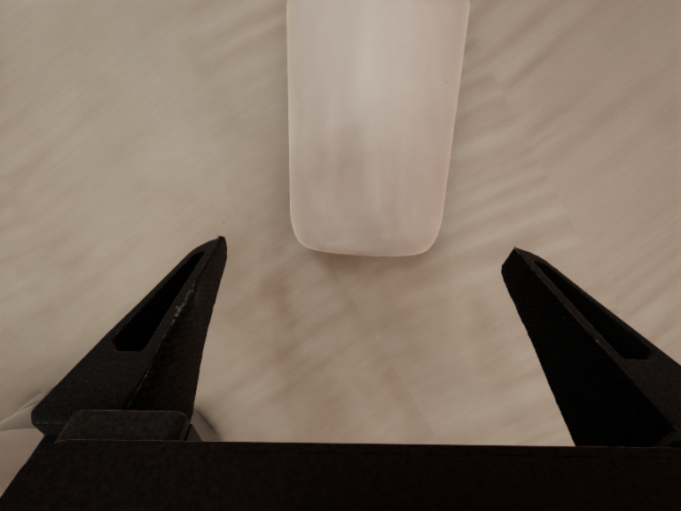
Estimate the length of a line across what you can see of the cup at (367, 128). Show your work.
Actual size ≈ 6.5 cm
Endpoints: (289, 128), (453, 128)
Size in the image = 453 − 289 = 164 px
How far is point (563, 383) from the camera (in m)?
0.089
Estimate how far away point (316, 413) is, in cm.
20.0
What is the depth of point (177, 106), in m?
0.182
